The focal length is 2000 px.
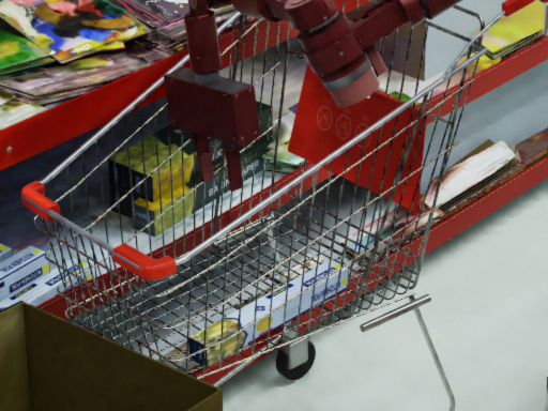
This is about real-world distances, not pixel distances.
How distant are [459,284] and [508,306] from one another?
0.121 metres

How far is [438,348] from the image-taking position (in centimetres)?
372.2

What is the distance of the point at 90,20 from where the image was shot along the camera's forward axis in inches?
121.93

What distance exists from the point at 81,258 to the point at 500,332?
0.896 metres

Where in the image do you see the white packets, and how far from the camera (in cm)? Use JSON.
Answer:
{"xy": [461, 181], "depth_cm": 392.0}

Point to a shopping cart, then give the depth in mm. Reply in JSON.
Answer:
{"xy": [368, 139], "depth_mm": 3176}

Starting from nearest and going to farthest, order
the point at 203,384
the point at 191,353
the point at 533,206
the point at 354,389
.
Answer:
the point at 203,384 → the point at 191,353 → the point at 354,389 → the point at 533,206

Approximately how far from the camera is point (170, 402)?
2860 millimetres

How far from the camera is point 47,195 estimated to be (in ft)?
11.410

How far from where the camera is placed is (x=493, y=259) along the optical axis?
13.128ft

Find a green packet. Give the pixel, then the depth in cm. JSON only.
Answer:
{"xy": [20, 48], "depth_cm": 302.0}

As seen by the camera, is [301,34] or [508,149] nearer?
[301,34]

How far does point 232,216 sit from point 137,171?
0.181 meters

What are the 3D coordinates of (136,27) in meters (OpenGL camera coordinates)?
(-0.214, 0.278, -3.115)

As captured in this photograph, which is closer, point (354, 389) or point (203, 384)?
point (203, 384)

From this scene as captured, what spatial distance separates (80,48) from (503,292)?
1.204 m

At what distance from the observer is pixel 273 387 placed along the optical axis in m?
3.611

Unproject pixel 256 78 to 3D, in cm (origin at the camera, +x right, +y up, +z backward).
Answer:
(-3.4, 24.6, -388.1)

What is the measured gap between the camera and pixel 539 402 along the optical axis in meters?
3.566

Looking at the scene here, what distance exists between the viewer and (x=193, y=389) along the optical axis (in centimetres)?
281.6
